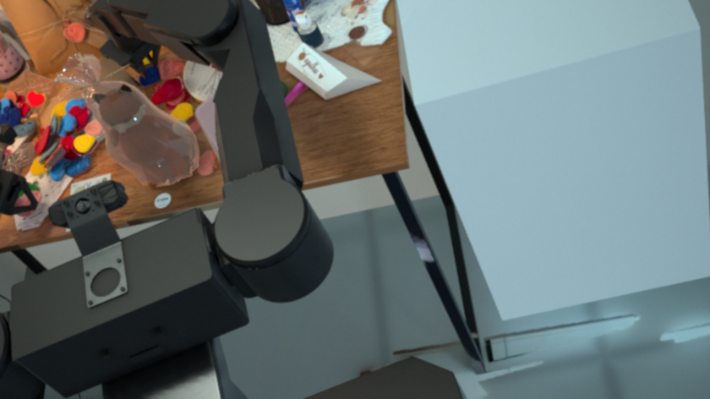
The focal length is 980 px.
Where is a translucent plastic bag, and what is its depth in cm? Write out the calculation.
Pixel: (144, 140)
Edge pixels: (68, 58), (185, 177)
Size in the image = sqrt((185 - 68)^2 + (177 - 58)^2) = 167 px
Physical size ≈ 27.3 cm
Depth = focal length * physical size / size in the image = 980 * 27.3 / 167 = 160.2 cm
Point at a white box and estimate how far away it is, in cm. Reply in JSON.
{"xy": [331, 79], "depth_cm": 160.4}
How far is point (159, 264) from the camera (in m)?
1.17
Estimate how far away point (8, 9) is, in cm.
183.4
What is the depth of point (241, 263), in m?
1.13
